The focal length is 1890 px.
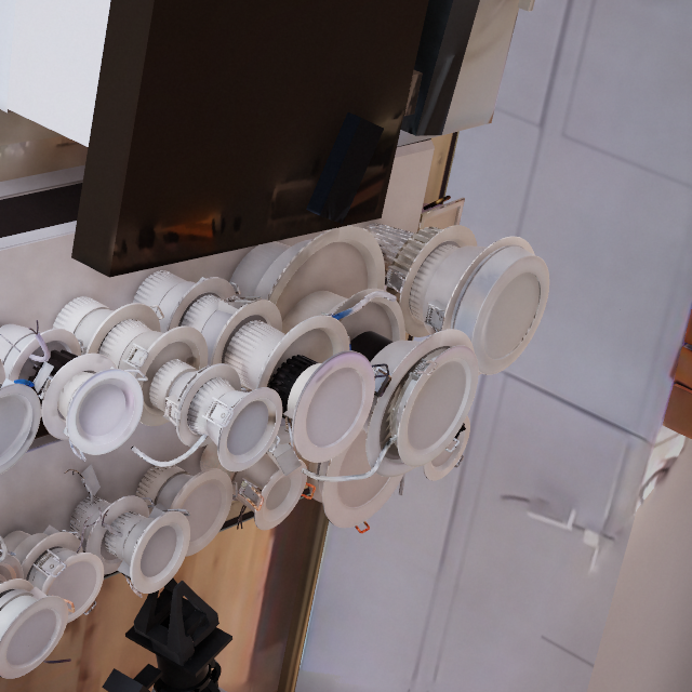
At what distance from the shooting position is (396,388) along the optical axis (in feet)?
6.53

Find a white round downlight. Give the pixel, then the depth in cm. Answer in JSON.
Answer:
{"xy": [149, 550], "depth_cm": 200.8}

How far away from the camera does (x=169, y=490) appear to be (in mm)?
2111

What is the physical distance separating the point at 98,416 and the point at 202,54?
409 mm

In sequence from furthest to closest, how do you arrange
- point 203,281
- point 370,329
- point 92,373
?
point 370,329 > point 203,281 > point 92,373

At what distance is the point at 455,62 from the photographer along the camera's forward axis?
1856 millimetres

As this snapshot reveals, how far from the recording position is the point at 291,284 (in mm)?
2055

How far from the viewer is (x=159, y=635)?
2087mm

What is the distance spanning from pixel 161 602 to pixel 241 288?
0.36 metres

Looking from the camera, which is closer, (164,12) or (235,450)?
(164,12)

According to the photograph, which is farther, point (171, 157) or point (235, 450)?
point (235, 450)

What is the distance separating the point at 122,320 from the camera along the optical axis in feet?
6.18

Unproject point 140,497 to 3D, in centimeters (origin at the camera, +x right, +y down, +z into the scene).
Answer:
(-22.4, 16.5, 205.5)

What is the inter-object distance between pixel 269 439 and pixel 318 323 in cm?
13.1

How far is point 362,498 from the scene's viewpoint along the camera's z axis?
2.30 metres

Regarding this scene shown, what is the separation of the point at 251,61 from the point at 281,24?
4.3 cm

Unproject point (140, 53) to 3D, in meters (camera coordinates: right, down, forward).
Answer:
(-0.162, -0.231, 1.492)

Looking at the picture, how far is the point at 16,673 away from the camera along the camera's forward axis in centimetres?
186.6
